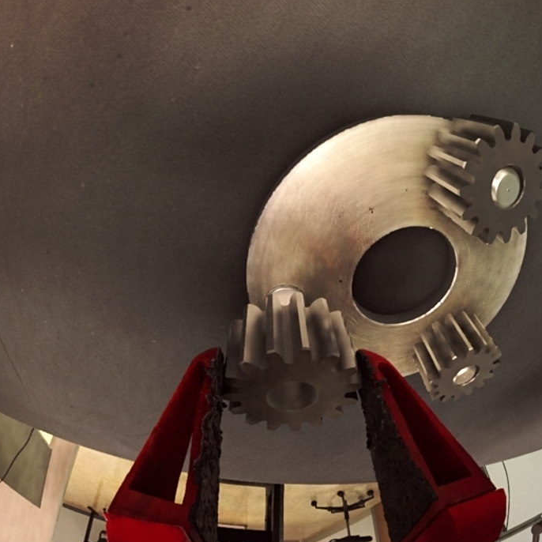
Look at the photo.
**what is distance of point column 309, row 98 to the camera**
Around 3.7 in.

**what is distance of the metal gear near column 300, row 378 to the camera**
Around 3.2 in.

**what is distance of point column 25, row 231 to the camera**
Around 4.7 in.

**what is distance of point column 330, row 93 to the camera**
Around 3.7 in.

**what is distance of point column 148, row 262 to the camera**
Around 5.1 in.

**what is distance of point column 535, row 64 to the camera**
Around 3.0 in.

